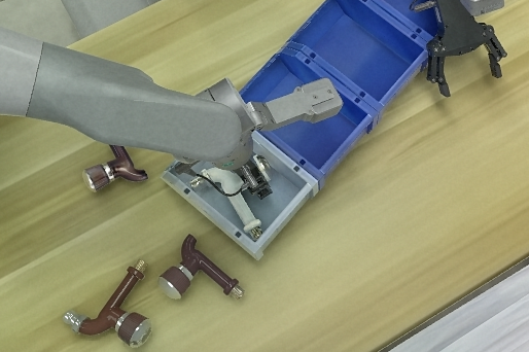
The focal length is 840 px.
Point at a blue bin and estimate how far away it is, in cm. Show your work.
Pixel: (374, 42)
Endpoints: (314, 13), (406, 86)
Apparent size = sqrt((406 - 314)^2 + (86 - 13)^2) = 117 px
True size ≈ 16.9 cm
Distance from the camera = focal length * true size / apparent size = 840 * 16.9 / 117 = 121.3 cm
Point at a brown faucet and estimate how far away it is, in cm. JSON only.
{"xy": [136, 331], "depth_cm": 105.3}
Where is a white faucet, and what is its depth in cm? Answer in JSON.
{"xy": [237, 204], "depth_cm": 113.2}
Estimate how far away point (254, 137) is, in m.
1.108
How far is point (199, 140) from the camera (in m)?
0.808
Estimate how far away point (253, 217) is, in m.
1.131
